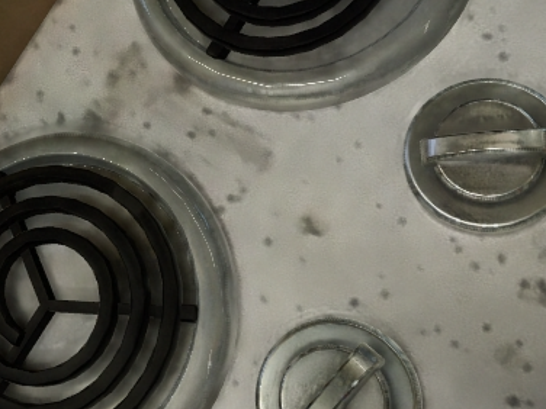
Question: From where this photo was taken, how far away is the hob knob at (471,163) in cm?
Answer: ~29.0 cm

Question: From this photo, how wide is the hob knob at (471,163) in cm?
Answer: ~3.5 cm

